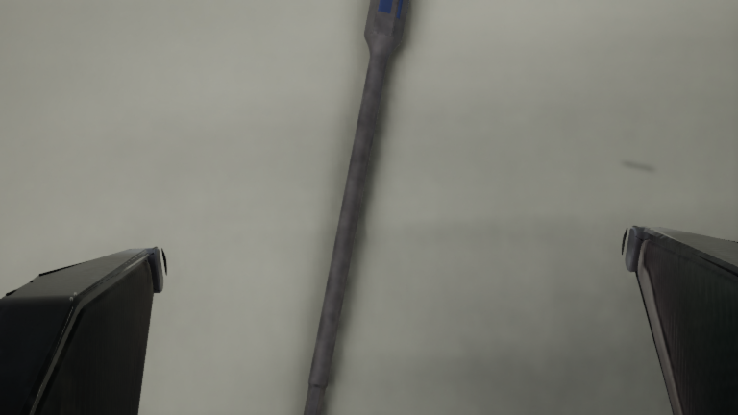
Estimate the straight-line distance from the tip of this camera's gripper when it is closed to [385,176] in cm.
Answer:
5.5

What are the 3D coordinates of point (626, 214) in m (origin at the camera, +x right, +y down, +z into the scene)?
(0.046, 0.001, 0.159)

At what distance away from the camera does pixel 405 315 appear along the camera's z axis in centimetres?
15.6

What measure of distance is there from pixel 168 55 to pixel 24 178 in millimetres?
35

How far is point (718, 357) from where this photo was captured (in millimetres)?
84

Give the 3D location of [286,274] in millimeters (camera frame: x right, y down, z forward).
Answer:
(-15, 12, 158)

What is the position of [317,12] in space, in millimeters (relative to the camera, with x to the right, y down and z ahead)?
(-10, -37, 168)

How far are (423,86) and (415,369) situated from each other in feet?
0.170

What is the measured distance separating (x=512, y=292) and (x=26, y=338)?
0.331ft

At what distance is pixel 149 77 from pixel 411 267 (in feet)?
0.199

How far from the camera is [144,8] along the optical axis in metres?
0.168

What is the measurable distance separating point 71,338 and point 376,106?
3.74 inches

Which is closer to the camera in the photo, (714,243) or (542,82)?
(714,243)

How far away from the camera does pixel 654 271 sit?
10.0 cm

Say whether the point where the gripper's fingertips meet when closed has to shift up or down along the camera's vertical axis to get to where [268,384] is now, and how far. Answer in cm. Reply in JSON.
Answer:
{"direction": "down", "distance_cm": 2.5}

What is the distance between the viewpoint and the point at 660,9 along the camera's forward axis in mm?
167

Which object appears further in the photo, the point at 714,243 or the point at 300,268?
the point at 300,268

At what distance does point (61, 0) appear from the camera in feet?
0.554

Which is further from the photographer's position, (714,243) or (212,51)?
(212,51)

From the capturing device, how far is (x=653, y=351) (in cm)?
15.4

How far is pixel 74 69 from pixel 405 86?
6.3cm

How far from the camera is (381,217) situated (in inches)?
6.28

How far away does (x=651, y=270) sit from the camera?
101mm

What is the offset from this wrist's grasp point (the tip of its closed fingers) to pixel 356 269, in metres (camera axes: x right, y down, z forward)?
(-0.005, 0.005, 0.050)

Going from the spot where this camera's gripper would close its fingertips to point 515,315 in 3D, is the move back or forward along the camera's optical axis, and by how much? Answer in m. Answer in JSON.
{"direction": "forward", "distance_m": 0.048}
